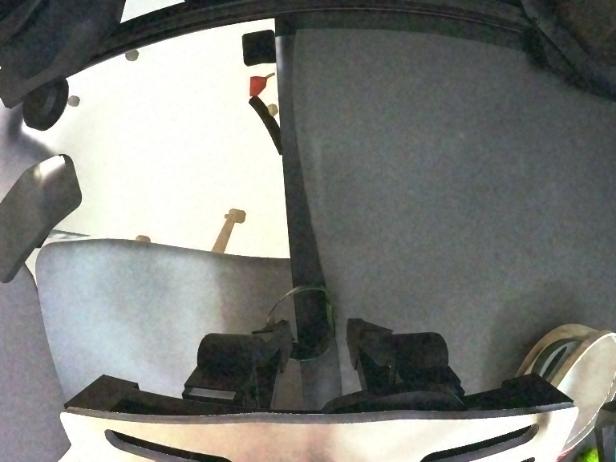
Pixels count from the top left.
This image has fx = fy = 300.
In the gripper's own coordinates, how far up or down is pixel [552, 100] from its approach axis?
Up: 17.2 centimeters.

Would the jaws have to travel up or down in the wrist-cam image to be aimed directly at pixel [508, 97]?
Up.

To get my fingers lined up with pixel [508, 97], which way and how far do I move sideways?
Right: 15.1 centimeters.

Robot self-check: advance 2.8 centimeters in gripper direction; still short of pixel [552, 100]? Write 1 for yes and 0 for no.
0

distance gripper fingertips→pixel [547, 301]?
Approx. 19.2 centimeters.

how far forward along the approach axis is pixel [508, 97] relative to the finger tips
Approx. 1.2 centimeters.

What is the lateral distance, with direction, from the gripper tips to pixel [552, 100]?
Right: 20.6 centimeters.

